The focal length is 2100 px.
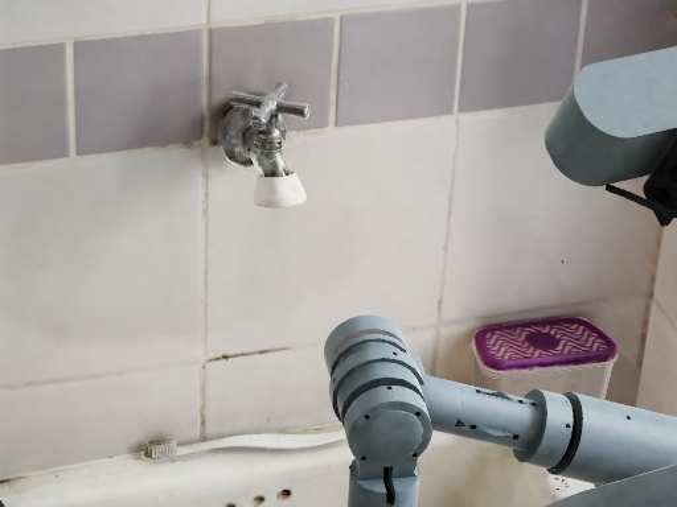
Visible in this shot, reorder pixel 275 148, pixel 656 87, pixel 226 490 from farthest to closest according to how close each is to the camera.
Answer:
pixel 226 490 > pixel 275 148 > pixel 656 87

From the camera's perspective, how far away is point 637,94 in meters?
0.965

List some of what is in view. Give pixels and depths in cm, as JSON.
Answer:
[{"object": "silver tap handle", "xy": [270, 104], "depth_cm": 158.5}, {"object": "white brush", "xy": [261, 441], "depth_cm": 180.2}, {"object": "silver tap spout", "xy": [273, 182], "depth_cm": 158.4}]

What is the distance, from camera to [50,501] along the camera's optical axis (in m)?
1.754

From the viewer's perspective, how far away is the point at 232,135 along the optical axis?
1.636 meters

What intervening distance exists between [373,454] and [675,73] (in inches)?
14.23

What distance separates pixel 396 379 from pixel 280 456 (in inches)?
22.52

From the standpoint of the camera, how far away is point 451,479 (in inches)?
73.25

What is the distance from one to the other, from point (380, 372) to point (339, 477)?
1.909 feet

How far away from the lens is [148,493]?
5.816ft

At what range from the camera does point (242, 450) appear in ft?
5.940

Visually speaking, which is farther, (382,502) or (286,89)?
(286,89)

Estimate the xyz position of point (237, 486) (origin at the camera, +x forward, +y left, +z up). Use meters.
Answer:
(1.794, 0.086, -0.199)

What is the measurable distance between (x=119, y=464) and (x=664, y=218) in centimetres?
89.9

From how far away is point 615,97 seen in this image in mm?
961

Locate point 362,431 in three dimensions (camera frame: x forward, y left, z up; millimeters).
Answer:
(1234, -14, -104)

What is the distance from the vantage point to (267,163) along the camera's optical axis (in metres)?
1.596
